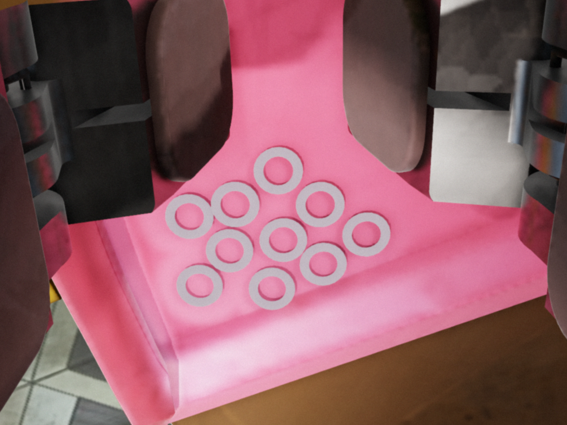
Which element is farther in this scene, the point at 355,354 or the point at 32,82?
the point at 355,354

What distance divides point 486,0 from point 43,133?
6.3cm

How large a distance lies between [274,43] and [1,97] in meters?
0.116

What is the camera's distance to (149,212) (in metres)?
0.111

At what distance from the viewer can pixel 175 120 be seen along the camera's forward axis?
10.9 centimetres

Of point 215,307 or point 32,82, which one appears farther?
point 215,307

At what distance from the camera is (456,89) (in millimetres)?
103

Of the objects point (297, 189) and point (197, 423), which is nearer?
point (297, 189)

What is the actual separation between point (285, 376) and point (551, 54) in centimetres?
13.9

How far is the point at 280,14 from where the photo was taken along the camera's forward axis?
17.4 cm

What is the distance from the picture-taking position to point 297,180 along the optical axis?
0.614 ft

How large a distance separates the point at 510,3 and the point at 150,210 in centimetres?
6.0

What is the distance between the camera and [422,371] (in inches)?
8.49

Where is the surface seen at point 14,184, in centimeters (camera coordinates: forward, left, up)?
(7.0, 2.7, 0.3)

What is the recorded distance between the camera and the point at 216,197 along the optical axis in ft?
0.619

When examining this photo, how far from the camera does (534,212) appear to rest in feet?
0.319

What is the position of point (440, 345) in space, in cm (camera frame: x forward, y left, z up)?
(21.2, -4.7, -4.0)
